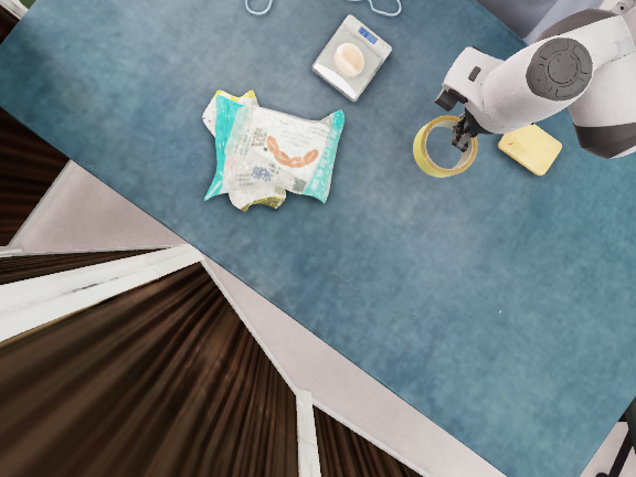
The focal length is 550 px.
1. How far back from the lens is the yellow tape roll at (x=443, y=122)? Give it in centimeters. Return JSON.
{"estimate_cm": 92.3}
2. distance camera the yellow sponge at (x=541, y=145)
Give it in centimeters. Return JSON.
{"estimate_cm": 104.5}
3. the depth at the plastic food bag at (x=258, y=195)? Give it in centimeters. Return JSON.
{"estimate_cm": 102.9}
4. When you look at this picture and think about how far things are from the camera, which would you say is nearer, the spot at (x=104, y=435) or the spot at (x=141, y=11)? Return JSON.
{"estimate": "spot at (x=104, y=435)"}
